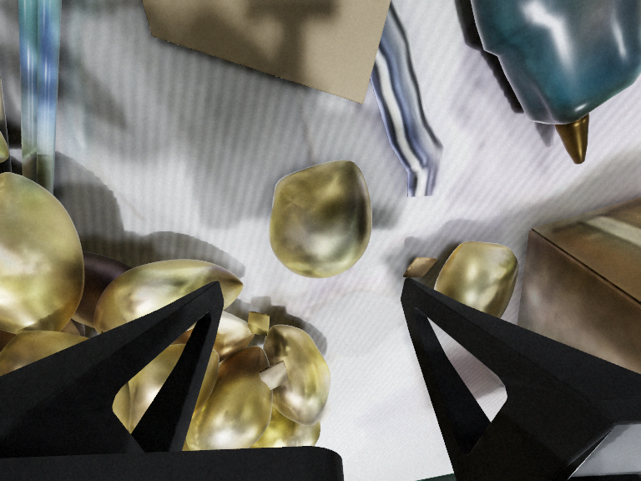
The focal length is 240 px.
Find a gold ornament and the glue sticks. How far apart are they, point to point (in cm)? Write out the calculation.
Gold ornament: at (304, 235), depth ≈ 14.6 cm
Glue sticks: at (47, 44), depth ≈ 11.6 cm
Difference across the image ≈ 15.5 cm
Depth difference = 14.6 - 11.6 = 3.0 cm
Straight-line distance = sqrt(difference across the image^2 + depth difference^2) = sqrt(15.5^2 + 3.0^2) = 15.8 cm
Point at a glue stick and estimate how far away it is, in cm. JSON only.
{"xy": [29, 21], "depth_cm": 11.2}
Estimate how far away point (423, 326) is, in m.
0.102
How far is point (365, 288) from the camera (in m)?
0.207
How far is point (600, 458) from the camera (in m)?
0.044
